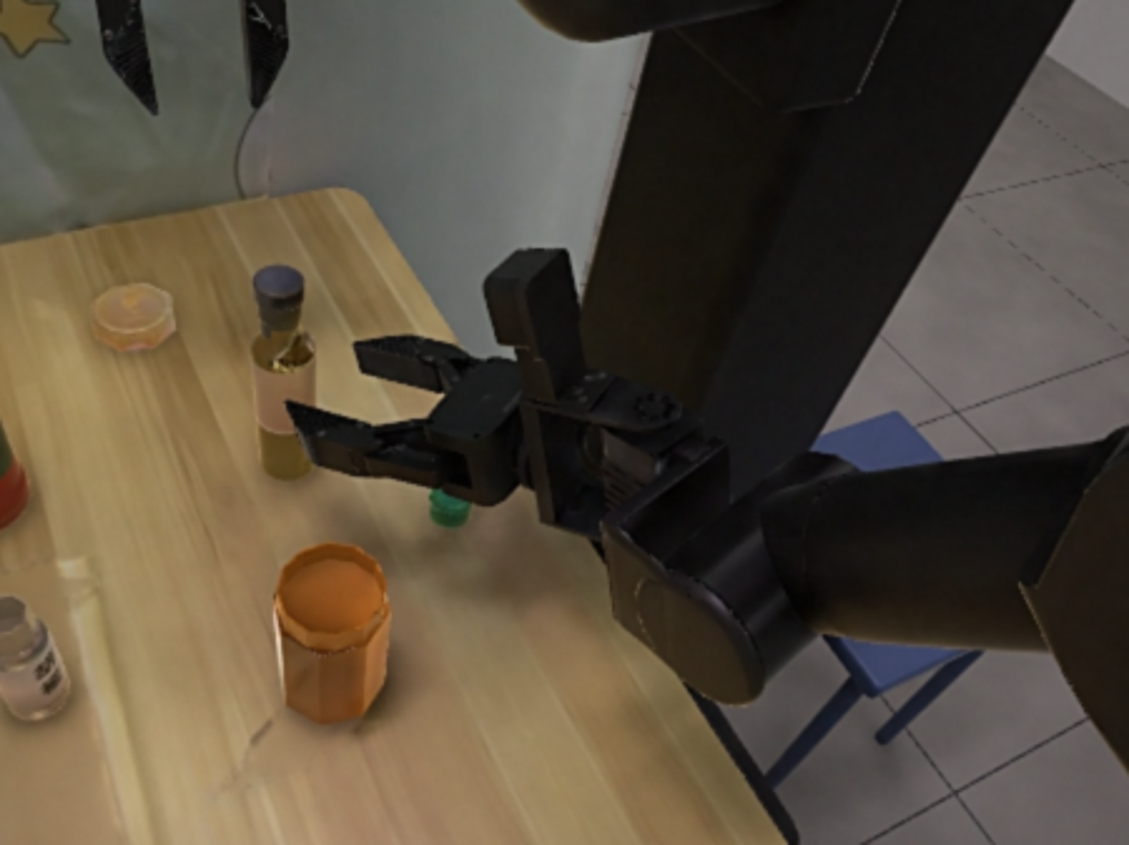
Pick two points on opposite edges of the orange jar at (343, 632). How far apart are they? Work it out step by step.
Actual size ≈ 6.6 cm
Edges: (276, 638), (388, 629)
Size in the image = sqrt((388 - 276)^2 + (638 - 629)^2) = 112 px
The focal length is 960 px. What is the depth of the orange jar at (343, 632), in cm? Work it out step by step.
Depth = focal length * actual size / size in the image = 960 * 6.6 / 112 = 56.6 cm
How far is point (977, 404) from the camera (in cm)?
202.2
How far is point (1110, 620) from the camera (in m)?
0.260
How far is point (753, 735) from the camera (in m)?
1.452
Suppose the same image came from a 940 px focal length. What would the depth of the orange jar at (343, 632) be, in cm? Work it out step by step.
Depth = focal length * actual size / size in the image = 940 * 6.6 / 112 = 55.4 cm
